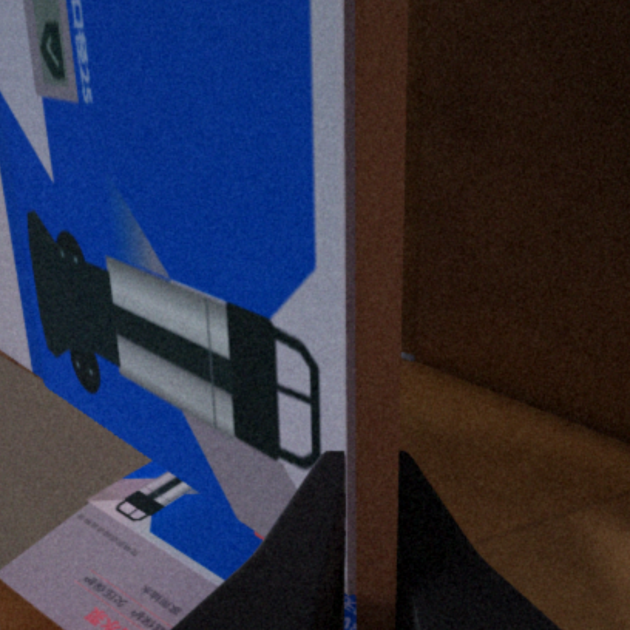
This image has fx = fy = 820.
Estimate the distance from the camera to the point at x=260, y=479. [centimeters]
22.7
Tell me how far it is between the point at x=408, y=383 and the point at x=610, y=494. [centimeters]
13.8
Can you tell if the point at x=499, y=501 is more than 18 cm away from the camera?
Yes.
How far is the point at x=610, y=494 from where the picture was taken in centimeters?
31.2
